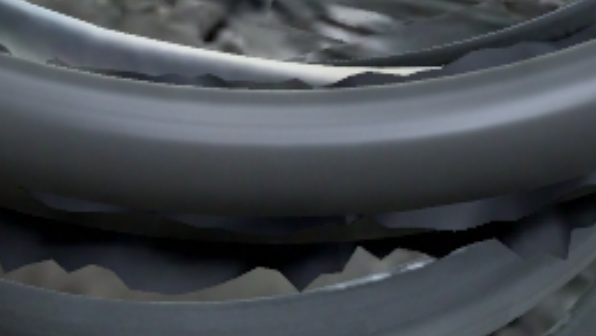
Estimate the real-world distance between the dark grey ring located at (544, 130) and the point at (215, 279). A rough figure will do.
2 in
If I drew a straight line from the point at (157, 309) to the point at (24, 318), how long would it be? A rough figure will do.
1 in
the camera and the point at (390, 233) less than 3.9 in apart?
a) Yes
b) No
b
